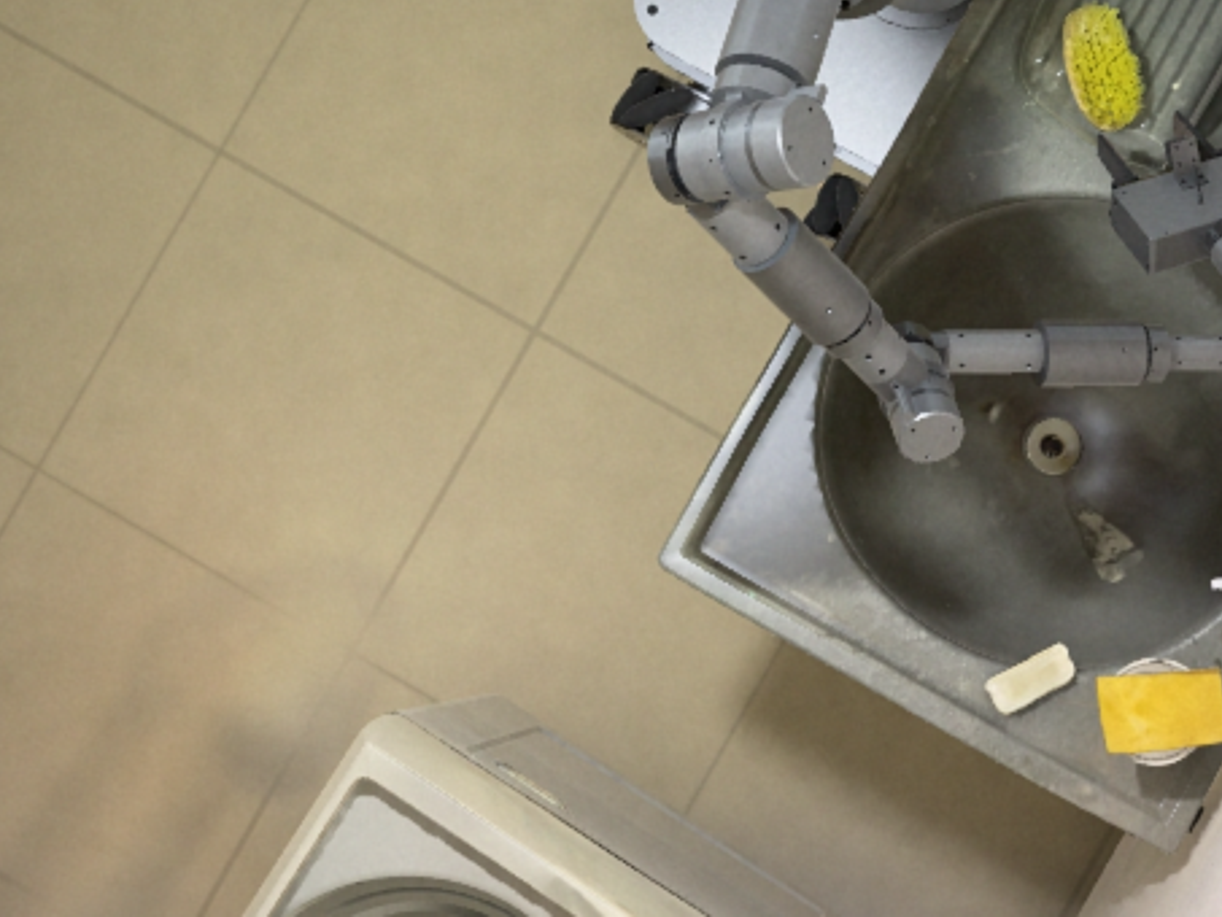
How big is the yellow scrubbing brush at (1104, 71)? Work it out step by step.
Physical size ≈ 12.6 cm
Opposite edges: (1082, 5), (1123, 126)
Size in the image = √((1123 − 1082)² + (126 − 5)²) = 128 px
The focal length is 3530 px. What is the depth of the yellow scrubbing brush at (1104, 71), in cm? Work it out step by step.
Depth = focal length × physical size / size in the image = 3530 × 12.6 / 128 = 347.5 cm
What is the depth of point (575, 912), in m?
3.309
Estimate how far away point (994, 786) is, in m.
4.231
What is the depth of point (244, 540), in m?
4.317
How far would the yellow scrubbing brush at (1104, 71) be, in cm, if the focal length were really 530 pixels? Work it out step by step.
Depth = focal length × physical size / size in the image = 530 × 12.6 / 128 = 52.2 cm
